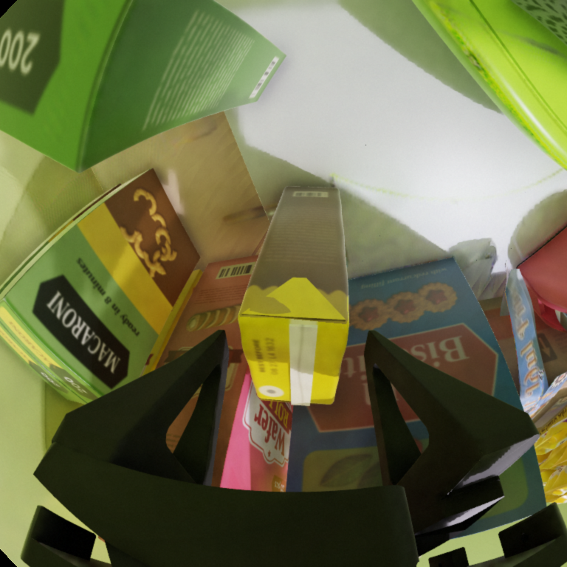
**The blue banner strip at [529, 347]: how do the jaws need to move on all three axes to get there? Report lengths in inches.**
7.2 to the right, then 1.7 down, then 1.0 forward

**How far laterally do the gripper fingers have to travel to be aligned with the spot at pixel [173, 275]? Report lengths in inches.**
3.6 to the left

**The spot at pixel [173, 275]: still ahead of the fingertips after they advance 5.5in in the direction they face? Reply YES or NO.**
NO

**Which side would I find the spot at pixel [431, 294] on relative to my fingers, left or right?**
right

**Distance, please: fingertips to the spot at pixel [543, 297]. Report lengths in inches.**
8.6

**What is the forward (approach-axis) distance from the jaw tips to the spot at pixel [431, 294]? Report lengths in inches.**
2.8

